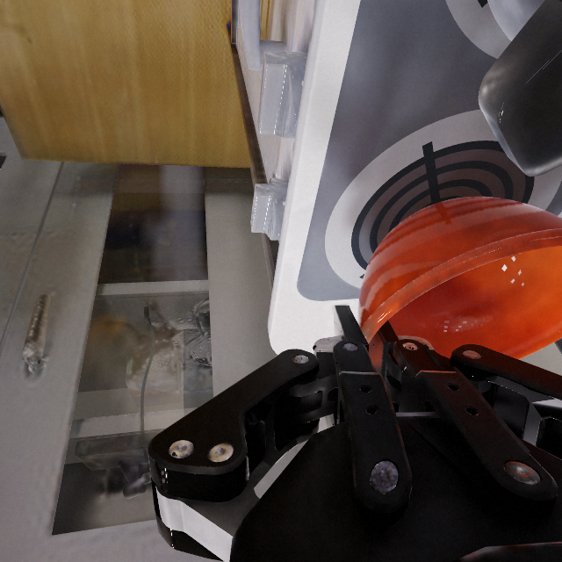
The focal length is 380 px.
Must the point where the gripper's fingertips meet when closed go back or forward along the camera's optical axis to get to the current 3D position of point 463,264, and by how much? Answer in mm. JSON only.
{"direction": "back", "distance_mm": 53}

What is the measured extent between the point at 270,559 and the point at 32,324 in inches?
24.54

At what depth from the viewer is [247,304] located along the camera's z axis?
67.3cm

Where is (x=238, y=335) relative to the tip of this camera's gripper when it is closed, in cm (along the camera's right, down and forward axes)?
(-10.5, 7.1, 45.8)

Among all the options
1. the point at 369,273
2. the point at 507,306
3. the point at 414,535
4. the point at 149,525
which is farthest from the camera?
the point at 149,525

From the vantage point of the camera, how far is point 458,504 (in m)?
0.072

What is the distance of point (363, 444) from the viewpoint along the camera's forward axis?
78 mm

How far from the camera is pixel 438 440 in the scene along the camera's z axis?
0.290 feet

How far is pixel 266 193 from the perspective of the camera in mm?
223

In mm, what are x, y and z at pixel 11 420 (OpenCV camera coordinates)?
(-360, 186, 506)

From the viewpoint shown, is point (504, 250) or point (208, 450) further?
point (504, 250)

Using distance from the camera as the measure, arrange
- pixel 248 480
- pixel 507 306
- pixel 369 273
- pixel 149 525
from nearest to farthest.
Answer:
1. pixel 248 480
2. pixel 369 273
3. pixel 507 306
4. pixel 149 525

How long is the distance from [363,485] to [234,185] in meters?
0.857

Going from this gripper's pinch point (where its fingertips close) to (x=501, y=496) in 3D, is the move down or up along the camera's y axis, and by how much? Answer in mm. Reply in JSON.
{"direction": "down", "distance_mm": 20}

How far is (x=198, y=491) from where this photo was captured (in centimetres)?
8.1

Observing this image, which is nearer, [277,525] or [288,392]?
[277,525]

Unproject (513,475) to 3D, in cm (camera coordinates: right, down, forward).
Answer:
(4.3, 3.6, 7.0)

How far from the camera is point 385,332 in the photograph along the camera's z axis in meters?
0.143

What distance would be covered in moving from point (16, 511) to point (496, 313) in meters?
0.553

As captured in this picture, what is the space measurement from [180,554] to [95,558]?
0.309ft

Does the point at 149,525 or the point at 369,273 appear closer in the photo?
the point at 369,273

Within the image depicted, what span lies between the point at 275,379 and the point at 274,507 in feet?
0.131

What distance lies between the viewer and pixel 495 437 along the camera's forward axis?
3.17 inches

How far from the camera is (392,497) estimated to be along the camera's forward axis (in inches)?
2.62

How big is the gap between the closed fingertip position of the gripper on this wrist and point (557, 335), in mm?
98

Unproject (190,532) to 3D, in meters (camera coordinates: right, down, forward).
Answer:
(-0.020, 0.055, 0.083)

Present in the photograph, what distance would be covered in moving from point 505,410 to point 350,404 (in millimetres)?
60
